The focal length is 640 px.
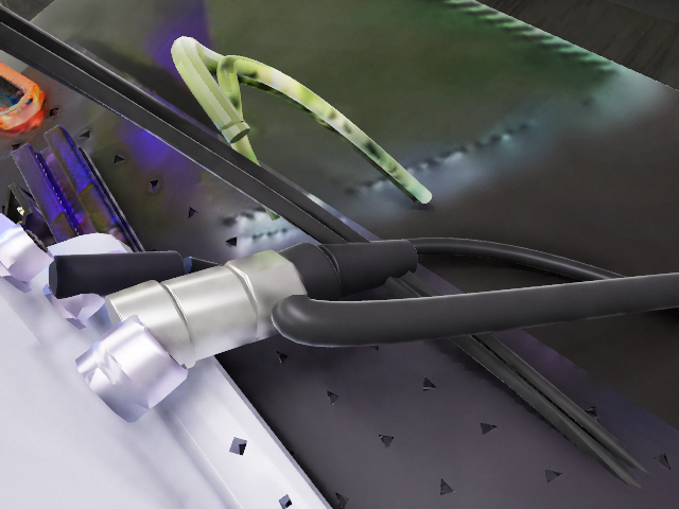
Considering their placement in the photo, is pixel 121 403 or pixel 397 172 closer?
pixel 121 403

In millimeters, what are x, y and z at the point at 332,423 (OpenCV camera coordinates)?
(-2, 61, 232)

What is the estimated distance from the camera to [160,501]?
13.9 centimetres

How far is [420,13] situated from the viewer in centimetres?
32.8

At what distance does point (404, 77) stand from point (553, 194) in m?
0.093

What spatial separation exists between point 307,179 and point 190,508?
0.563 ft

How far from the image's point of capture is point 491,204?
0.898 ft

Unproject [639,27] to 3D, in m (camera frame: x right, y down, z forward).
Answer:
(0.607, -0.461, 1.296)

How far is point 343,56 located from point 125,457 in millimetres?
238

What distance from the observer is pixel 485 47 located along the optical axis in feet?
1.024

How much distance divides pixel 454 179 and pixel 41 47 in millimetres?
181

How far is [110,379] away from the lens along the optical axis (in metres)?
0.157

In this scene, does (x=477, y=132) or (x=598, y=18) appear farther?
(x=598, y=18)

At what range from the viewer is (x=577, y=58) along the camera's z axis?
30.1 cm

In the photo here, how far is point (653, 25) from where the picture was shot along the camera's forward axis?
129.2 cm

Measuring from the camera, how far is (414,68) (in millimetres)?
313
